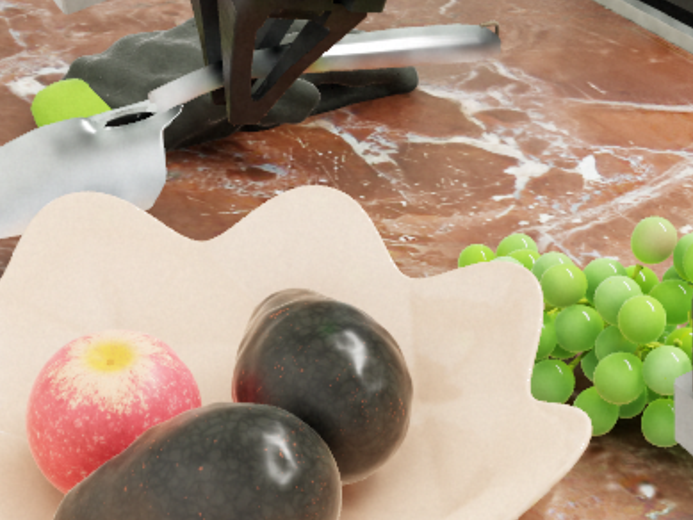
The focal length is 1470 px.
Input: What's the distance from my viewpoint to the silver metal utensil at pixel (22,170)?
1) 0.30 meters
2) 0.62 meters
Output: 2
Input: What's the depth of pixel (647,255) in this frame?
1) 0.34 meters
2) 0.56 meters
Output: 2
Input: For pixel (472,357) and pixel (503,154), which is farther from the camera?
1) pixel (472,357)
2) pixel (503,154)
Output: 2
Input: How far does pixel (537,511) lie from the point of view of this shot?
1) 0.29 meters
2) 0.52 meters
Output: 2
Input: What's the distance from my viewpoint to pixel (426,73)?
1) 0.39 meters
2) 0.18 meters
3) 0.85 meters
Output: 3
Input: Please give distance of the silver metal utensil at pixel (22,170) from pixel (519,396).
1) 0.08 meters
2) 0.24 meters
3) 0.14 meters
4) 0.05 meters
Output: 2
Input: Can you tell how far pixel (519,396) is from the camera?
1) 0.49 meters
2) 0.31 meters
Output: 1
